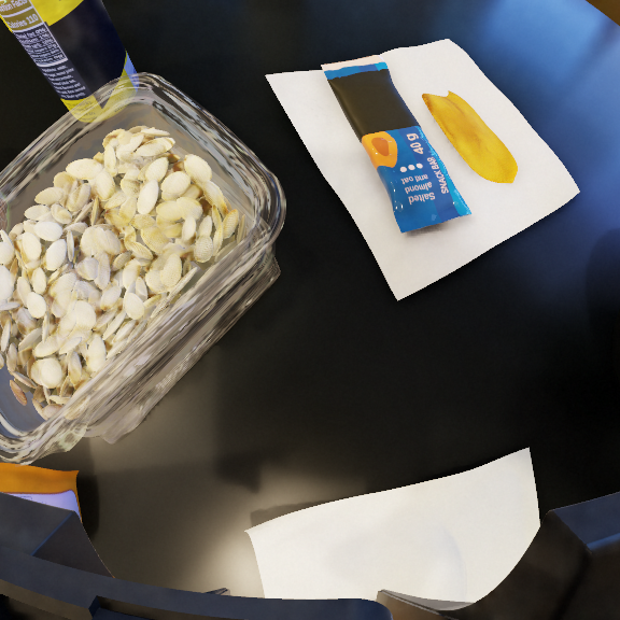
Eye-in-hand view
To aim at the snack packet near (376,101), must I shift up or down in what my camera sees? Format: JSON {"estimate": "up"}
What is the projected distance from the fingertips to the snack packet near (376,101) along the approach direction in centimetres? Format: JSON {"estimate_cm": 14.2}
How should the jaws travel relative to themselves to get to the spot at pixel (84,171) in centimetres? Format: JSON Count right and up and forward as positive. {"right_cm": -12.2, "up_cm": 17.3, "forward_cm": 9.1}
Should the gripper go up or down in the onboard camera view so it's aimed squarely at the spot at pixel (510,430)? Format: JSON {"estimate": "up"}
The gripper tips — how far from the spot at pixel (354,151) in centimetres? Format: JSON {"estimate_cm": 23.9}
